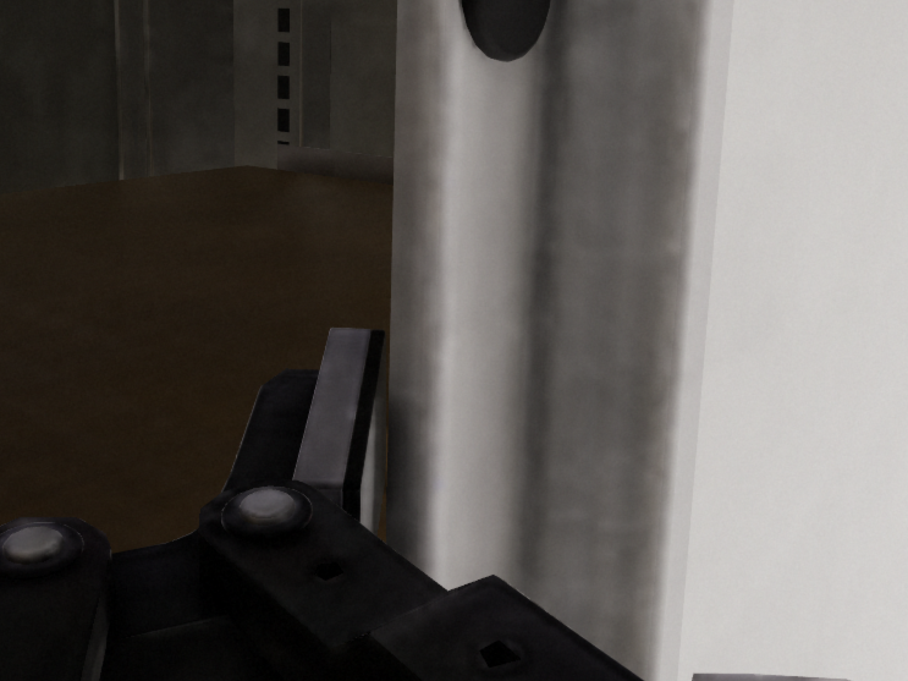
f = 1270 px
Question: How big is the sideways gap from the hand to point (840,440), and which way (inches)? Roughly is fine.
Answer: right: 1

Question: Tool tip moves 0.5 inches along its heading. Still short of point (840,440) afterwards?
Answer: Yes

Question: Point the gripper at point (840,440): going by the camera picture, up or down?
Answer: down

